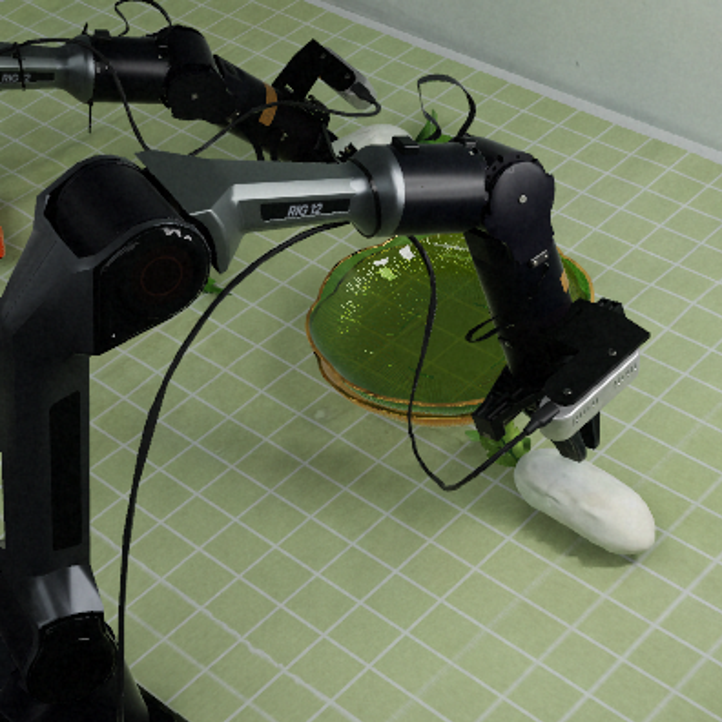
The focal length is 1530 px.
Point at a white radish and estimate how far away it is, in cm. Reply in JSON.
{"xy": [569, 482], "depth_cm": 116.5}
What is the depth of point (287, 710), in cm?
110.4
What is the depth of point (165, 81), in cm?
134.6
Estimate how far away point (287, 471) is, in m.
1.275
